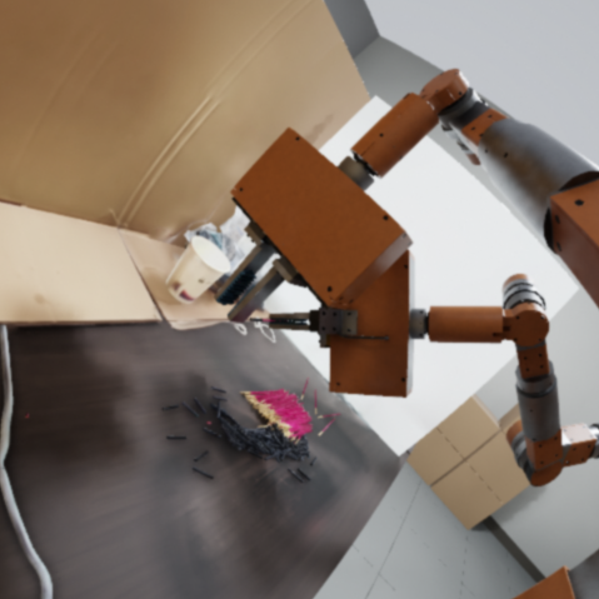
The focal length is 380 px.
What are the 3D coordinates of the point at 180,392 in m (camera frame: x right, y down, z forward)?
(-0.139, 0.106, 0.420)

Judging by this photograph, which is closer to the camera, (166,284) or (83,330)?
(83,330)

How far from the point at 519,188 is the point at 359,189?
0.461 feet

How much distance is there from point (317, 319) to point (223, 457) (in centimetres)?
18.2

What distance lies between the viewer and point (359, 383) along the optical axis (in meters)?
0.400

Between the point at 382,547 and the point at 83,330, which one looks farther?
the point at 382,547

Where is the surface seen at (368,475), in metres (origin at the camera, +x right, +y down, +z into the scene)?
(0.110, 0.290, 0.571)

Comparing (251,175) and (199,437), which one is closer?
(251,175)

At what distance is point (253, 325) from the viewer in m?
0.713

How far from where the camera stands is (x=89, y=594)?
17.1 cm

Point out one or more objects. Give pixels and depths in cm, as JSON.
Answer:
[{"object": "white cable", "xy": [1, 450], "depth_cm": 19.5}, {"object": "white paper cup", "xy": [194, 271], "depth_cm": 53.9}]

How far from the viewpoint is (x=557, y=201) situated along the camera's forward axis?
0.501ft

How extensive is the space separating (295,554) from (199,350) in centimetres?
29.6

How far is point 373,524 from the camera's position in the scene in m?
1.725

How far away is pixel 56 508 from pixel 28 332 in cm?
17.5

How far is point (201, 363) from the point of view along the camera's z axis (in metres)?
0.497

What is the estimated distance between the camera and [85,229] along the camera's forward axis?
18.94 inches

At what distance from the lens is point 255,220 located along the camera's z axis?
0.346 m
